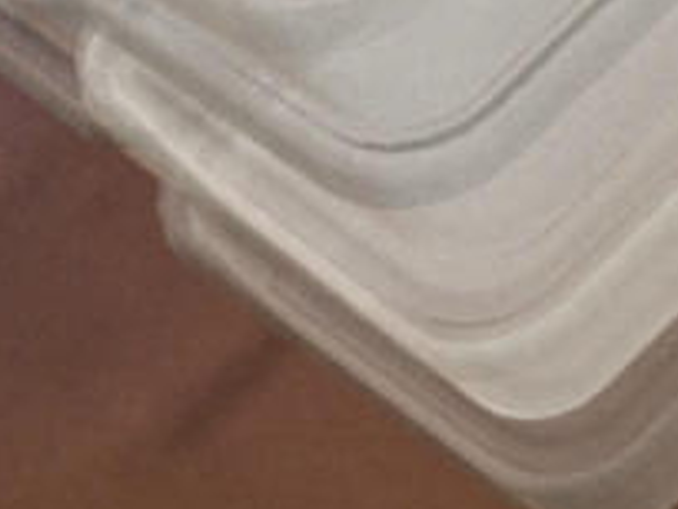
Camera-to-spot at (260,507) range? Answer in cm. Answer in JSON.
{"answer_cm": 39.6}
Camera-to-spot at (54,141) range? Answer in cm. Answer in JSON.
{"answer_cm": 47.2}
Camera-to-spot at (260,434) range? Answer in cm. Answer in JSON.
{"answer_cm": 40.6}
Camera-to-spot at (284,504) range? Answer in cm. Answer in JSON.
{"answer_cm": 39.5}
Camera-to-spot at (410,480) range? Answer in cm. Answer in JSON.
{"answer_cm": 38.9}
